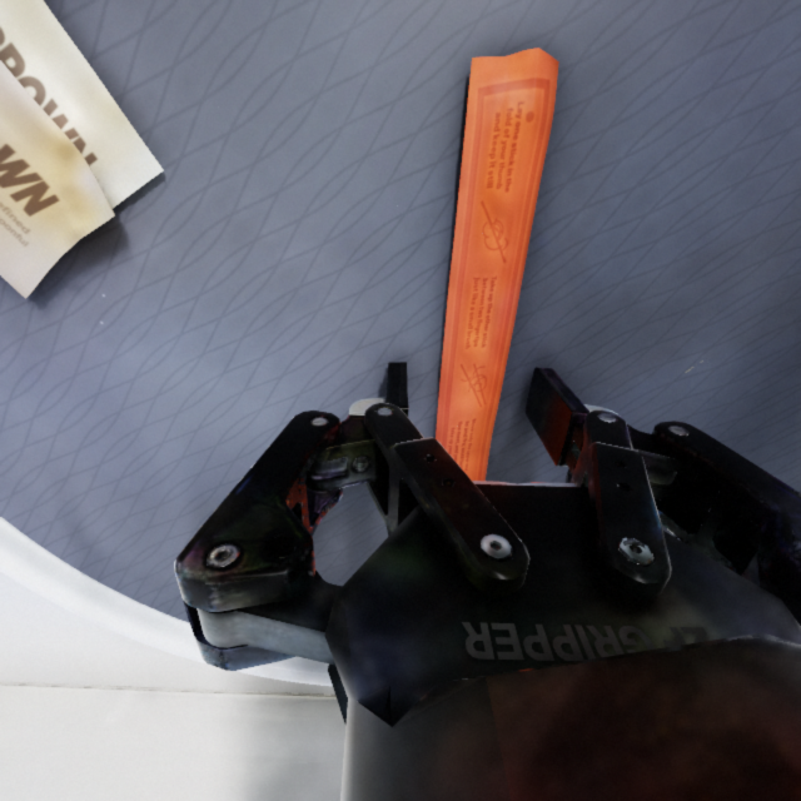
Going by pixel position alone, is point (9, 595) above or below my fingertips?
Below.
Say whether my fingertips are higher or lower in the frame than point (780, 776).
Higher.
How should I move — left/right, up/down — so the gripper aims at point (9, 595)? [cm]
26.0 cm to the left, then 14.4 cm down.
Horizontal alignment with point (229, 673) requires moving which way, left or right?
Left.
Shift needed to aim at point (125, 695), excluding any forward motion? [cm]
21.9 cm to the left, then 24.4 cm down.
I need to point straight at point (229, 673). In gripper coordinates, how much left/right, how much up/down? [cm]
14.6 cm to the left, then 23.1 cm down.
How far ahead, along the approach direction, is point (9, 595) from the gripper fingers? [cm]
1.2 cm.
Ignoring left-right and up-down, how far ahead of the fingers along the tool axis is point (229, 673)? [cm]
1.1 cm.
